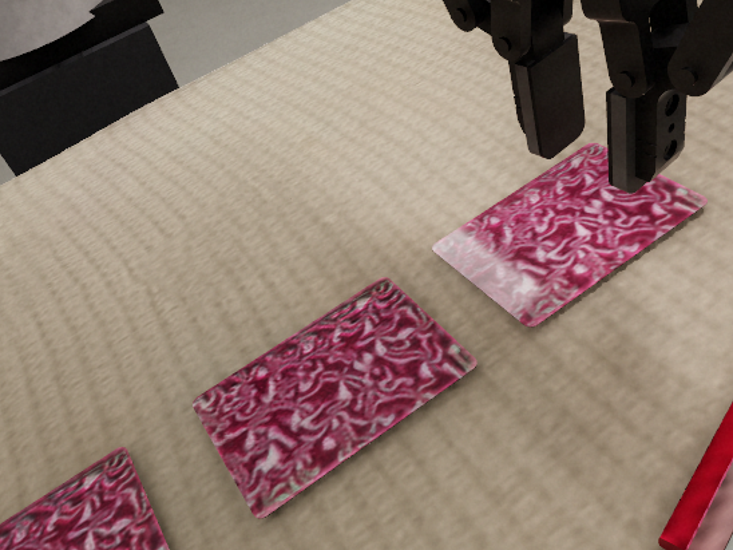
Estimate the camera's range to the pink patterned card at (533, 264).
Answer:
27.4 cm
Between the point at (416, 190) and the point at (47, 234), how much farther out is the latter?
Answer:
5.0 cm
distance from camera to the point at (31, 487)?
Answer:
26.3 cm
Which one is deeper in the image, the point at (709, 62) or the point at (518, 40)?
Answer:
the point at (518, 40)
Let me know the depth of the point at (527, 363).
Answer:
24.8 cm
Find the depth of the point at (14, 456).
Answer:
27.6 cm
